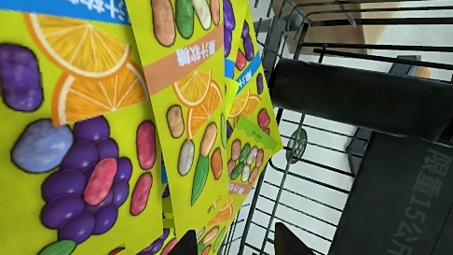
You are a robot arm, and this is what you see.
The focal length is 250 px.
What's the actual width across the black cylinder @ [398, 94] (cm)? Approximately 6.3 centimeters
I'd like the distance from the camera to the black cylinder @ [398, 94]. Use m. Approximately 0.263 meters
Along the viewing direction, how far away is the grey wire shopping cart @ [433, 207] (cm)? Approximately 30.5 centimeters
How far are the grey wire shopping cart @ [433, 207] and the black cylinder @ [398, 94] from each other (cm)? Approximately 15.3 centimeters
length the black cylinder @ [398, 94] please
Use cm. Approximately 17.1 centimeters
